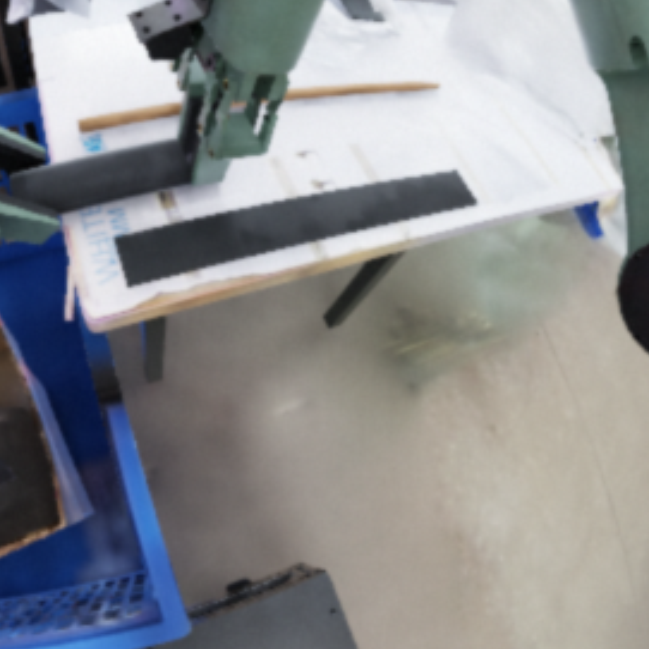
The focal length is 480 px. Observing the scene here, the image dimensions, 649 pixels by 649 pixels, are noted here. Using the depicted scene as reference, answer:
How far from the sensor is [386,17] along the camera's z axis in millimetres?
447

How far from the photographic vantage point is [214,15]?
18.9cm

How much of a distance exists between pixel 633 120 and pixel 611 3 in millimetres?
50

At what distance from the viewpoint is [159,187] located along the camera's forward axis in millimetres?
288

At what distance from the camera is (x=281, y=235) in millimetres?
309

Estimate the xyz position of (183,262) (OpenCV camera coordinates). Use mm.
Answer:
(-85, -38, 279)

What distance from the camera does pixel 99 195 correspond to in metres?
0.268

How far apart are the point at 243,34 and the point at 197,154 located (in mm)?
110

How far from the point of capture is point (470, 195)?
387 mm

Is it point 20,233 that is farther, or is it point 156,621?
point 156,621

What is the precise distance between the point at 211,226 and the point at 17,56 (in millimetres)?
831

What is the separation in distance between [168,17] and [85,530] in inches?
36.64

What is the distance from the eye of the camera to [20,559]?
74.0 cm

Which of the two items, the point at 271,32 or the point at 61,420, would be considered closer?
the point at 271,32

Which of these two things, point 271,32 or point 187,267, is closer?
point 271,32

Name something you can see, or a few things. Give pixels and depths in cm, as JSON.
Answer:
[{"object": "black strip", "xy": [281, 226], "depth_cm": 31.2}, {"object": "short black sleeve", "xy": [116, 176], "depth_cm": 27.4}]

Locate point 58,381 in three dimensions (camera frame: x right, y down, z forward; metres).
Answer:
(-0.558, 0.128, 0.902)

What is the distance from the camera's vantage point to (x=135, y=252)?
27.1 cm
